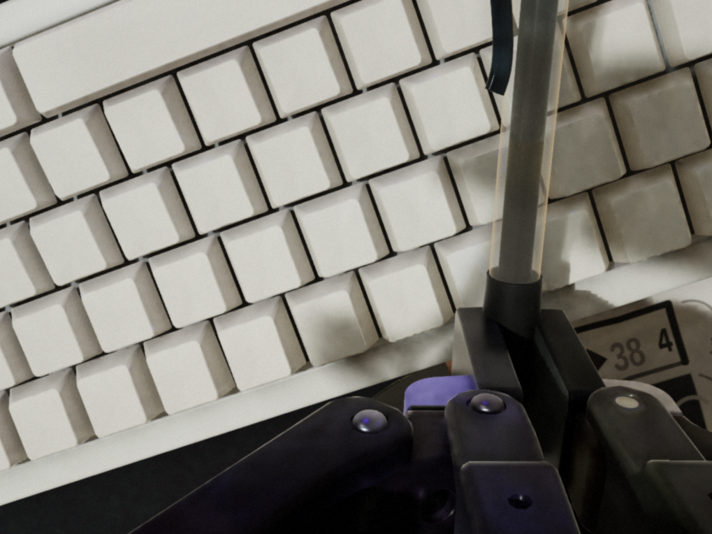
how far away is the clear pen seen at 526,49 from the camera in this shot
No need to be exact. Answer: 14 cm
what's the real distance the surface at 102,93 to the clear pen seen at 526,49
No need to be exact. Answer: 10 cm
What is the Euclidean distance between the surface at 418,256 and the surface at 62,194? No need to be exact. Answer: 8 cm
